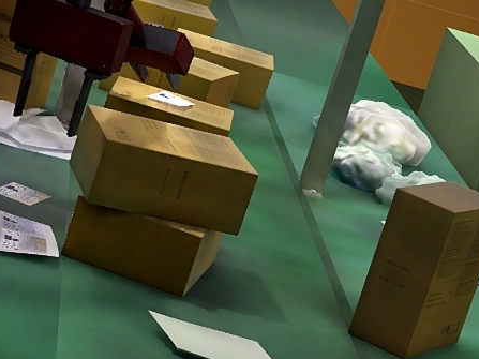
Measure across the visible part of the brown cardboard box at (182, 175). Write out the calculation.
Physical size ~ 26.0 cm
Endpoints: (72, 149), (252, 192)
Size in pixels = sqrt((252 - 72)**2 + (192 - 149)**2) = 185 px
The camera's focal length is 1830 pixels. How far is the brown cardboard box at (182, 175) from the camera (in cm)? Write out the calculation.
Distance from the camera = focal length * physical size / size in pixels = 1830 * 26.0 / 185 = 257.2 cm
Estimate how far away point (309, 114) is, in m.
3.856
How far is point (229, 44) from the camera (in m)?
3.851
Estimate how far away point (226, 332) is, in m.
2.306
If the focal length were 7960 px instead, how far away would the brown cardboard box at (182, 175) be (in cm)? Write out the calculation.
Distance from the camera = focal length * physical size / size in pixels = 7960 * 26.0 / 185 = 1118.7 cm
